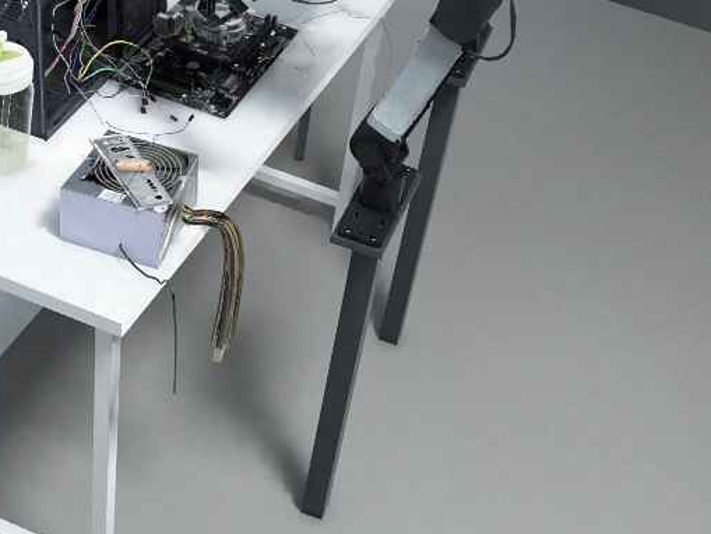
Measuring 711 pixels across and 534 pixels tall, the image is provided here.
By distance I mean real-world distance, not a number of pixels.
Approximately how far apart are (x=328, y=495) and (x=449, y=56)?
996mm

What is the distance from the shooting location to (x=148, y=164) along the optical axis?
1684 millimetres

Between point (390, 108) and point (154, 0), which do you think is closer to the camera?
point (390, 108)

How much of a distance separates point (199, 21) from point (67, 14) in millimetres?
228

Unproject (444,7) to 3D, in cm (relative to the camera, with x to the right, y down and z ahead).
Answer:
(11.3, -32.9, 157.1)

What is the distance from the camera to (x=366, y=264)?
191.2 cm

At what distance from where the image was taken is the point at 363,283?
6.352 ft

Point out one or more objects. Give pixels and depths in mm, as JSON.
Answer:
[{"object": "metal port shield plate", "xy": [147, 195], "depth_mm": 1649}, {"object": "grey power supply", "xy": [111, 220], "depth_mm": 1653}]

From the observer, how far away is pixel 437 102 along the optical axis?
2289mm

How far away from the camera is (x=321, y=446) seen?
2.201 metres

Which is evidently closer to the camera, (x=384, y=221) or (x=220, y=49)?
(x=384, y=221)

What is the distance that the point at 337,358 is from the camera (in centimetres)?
205.5

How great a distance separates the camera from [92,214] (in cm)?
165.4

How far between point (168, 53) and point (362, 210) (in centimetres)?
46.9

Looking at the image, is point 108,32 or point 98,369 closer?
point 98,369

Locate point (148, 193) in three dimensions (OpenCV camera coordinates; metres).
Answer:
(-0.275, -0.097, 1.652)

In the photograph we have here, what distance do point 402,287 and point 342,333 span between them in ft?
1.936

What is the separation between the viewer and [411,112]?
1.709m
